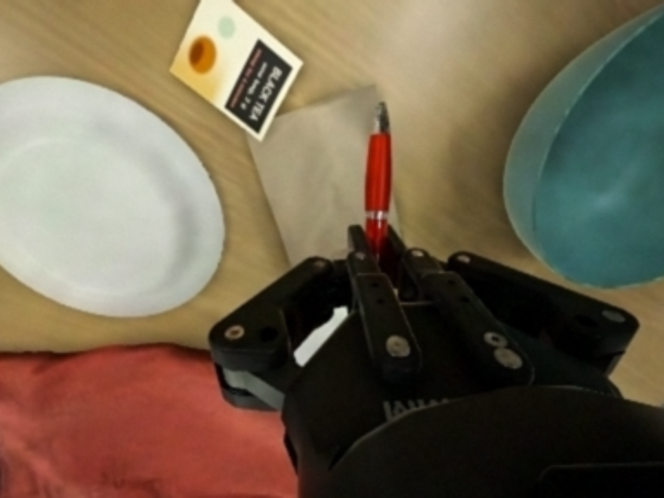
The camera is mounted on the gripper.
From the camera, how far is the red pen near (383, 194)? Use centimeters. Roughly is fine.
14 cm
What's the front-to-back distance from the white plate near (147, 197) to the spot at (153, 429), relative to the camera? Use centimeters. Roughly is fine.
7 cm
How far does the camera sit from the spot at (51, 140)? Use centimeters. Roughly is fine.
18 cm
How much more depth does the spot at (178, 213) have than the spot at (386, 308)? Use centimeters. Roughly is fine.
13 cm
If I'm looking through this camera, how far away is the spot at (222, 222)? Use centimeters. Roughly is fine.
23 cm
